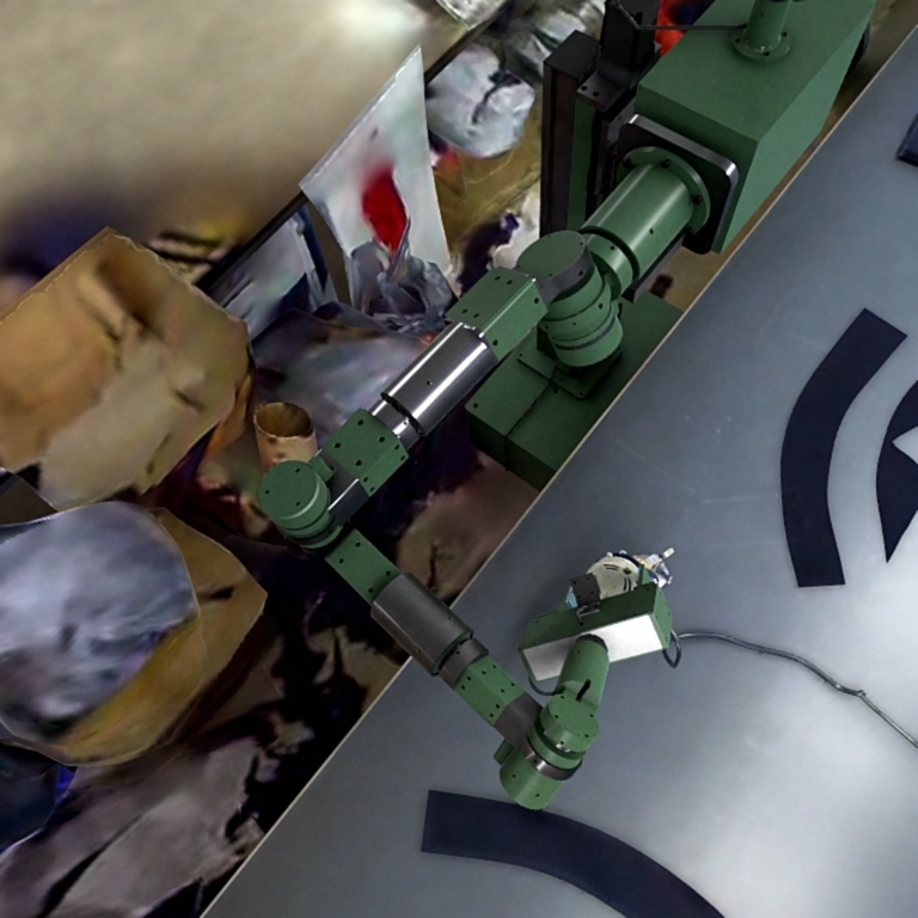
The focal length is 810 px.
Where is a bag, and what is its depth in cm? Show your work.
Location: (91, 632)
Endpoints: (103, 502), (103, 739)
Apparent span = 739 - 502 = 237 px
Physical span ≈ 45.1 cm
Distance from the camera = focal length * physical span / apparent span = 810 * 45.1 / 237 = 154.1 cm
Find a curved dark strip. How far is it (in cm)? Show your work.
Location: (652, 886)
Endpoints: (425, 812), (711, 904)
Apparent span = sqrt((711 - 425)^2 + (904 - 812)^2) = 300 px
Physical span ≈ 37.3 cm
Distance from the camera = focal length * physical span / apparent span = 810 * 37.3 / 300 = 100.7 cm
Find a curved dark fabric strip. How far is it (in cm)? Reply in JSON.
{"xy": [800, 454], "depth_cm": 123.6}
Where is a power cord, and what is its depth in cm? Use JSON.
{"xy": [764, 649], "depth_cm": 112.2}
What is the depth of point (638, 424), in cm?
128.1
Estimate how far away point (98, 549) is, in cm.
148.7
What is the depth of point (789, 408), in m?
1.272
